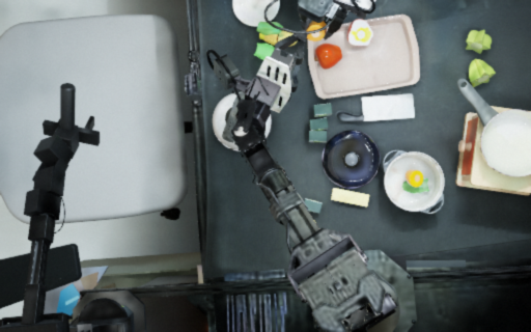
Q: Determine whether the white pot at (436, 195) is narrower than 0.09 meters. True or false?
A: False
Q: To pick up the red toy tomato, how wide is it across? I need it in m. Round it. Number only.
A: 0.05
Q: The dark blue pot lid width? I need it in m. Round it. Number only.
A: 0.12
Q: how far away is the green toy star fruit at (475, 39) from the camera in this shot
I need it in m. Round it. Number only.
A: 1.11
